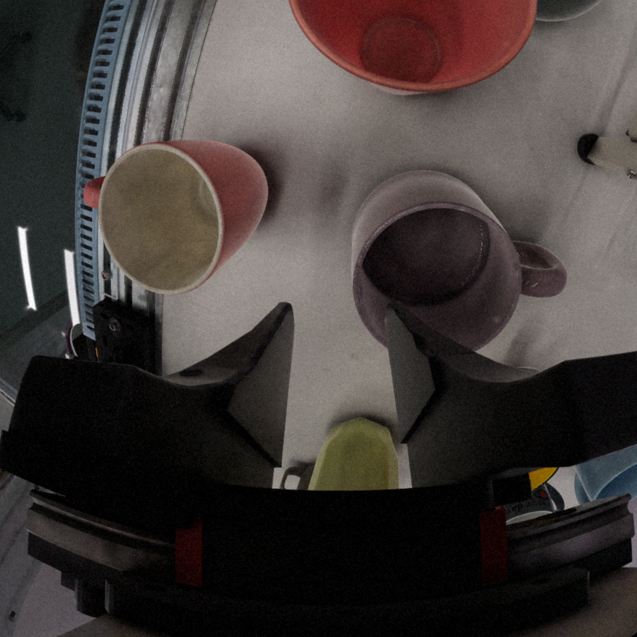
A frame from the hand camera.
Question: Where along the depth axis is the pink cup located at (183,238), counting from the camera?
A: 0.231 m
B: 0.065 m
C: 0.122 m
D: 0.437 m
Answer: A

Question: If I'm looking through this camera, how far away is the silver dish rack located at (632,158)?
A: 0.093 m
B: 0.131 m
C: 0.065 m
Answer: B

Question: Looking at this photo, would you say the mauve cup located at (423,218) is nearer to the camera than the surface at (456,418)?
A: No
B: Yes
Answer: A

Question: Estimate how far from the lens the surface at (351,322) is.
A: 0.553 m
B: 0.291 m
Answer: B

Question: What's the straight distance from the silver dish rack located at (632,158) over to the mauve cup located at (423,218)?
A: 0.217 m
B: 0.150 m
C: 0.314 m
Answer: B

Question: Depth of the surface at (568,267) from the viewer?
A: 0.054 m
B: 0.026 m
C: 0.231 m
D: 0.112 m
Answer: C

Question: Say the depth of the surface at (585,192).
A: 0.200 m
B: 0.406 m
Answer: A

